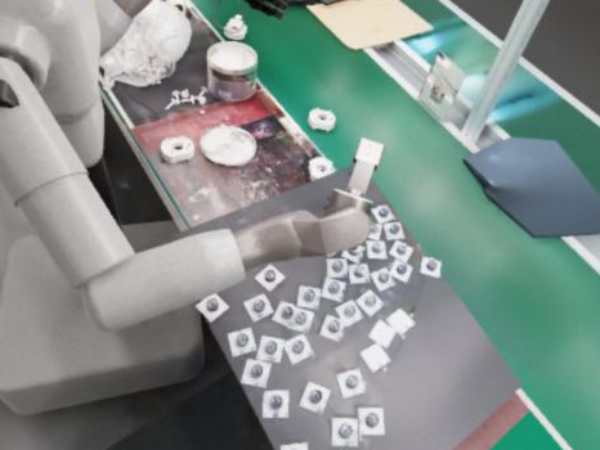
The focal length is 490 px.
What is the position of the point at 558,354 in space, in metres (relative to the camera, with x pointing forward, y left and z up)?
(0.995, -0.549, -0.276)

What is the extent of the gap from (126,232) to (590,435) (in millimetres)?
1382

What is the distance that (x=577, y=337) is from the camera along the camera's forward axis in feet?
3.353

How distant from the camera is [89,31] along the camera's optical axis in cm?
83.6

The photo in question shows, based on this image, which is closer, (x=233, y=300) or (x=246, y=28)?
(x=233, y=300)

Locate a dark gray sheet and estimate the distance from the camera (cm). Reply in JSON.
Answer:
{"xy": [420, 424], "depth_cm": 84.2}

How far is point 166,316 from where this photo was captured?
149.2cm

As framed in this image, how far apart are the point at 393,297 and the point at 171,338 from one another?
2.424ft

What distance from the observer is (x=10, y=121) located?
628 mm

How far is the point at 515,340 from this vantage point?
1.006 m

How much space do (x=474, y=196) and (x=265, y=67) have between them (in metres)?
0.723

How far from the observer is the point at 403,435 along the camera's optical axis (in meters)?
0.831

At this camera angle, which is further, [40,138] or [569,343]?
[569,343]

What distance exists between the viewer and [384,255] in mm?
1029

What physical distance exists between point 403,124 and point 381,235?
1.541ft

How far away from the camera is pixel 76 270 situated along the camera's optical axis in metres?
0.639

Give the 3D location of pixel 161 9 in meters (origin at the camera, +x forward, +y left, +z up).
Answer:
(1.364, 0.373, 0.594)

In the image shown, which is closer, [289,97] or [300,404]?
[300,404]
